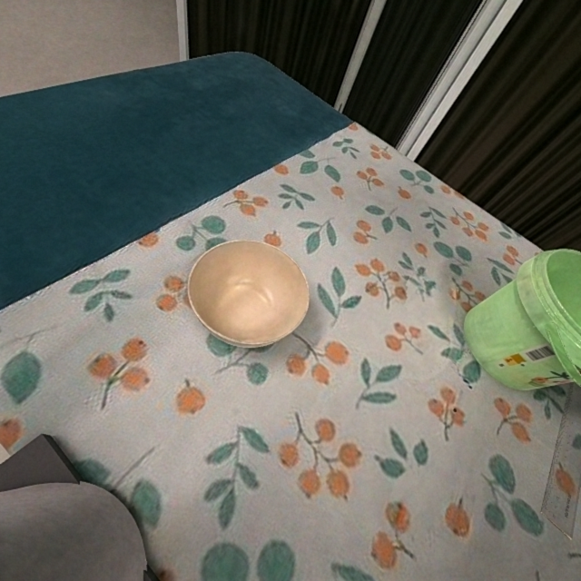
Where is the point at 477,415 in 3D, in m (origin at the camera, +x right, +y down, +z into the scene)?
(0.213, 0.142, 0.333)

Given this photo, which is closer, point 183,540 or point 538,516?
point 183,540

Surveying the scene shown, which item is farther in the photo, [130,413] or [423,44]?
[423,44]

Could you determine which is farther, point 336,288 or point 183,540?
point 336,288

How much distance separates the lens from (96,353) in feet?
0.888

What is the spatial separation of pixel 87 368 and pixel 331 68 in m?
1.166

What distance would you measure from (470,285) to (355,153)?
31.0 centimetres

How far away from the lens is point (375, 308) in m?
0.376

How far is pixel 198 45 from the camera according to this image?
1.118 m

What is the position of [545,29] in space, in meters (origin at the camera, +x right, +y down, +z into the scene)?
(0.461, -0.473, 0.531)

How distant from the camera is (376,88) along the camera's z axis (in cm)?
87.5

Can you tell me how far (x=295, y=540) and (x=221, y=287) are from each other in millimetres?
239

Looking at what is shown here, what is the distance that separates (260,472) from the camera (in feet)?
0.834

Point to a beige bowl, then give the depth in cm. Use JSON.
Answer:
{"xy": [238, 301], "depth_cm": 32.7}

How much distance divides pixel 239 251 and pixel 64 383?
7.76 inches

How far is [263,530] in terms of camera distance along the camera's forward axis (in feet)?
0.770

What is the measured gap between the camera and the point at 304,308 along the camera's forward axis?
0.951 feet

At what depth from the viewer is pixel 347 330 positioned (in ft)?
1.143
